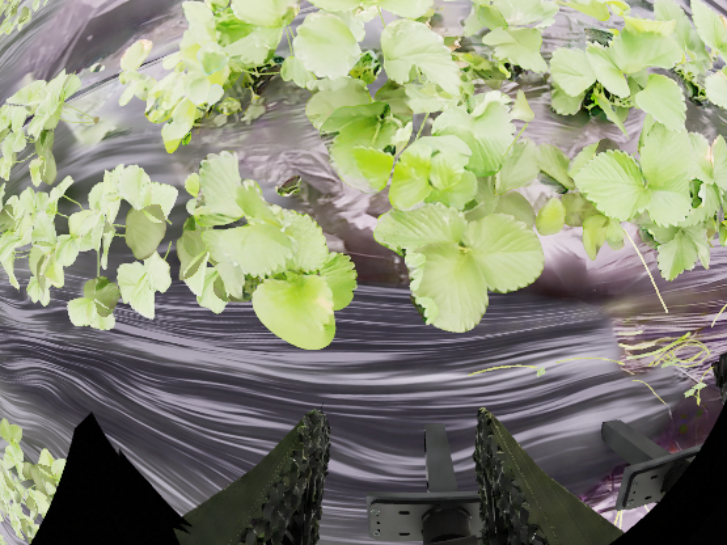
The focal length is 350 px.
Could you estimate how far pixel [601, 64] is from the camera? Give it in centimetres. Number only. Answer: 25.3
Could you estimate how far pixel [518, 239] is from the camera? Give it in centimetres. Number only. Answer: 30.5
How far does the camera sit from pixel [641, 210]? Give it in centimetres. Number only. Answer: 27.3
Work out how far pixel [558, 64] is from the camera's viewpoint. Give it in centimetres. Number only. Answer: 25.9
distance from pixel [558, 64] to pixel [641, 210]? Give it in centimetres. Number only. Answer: 17.3
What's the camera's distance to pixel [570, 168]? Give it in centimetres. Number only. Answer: 32.3
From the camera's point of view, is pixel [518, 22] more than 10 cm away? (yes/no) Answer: yes
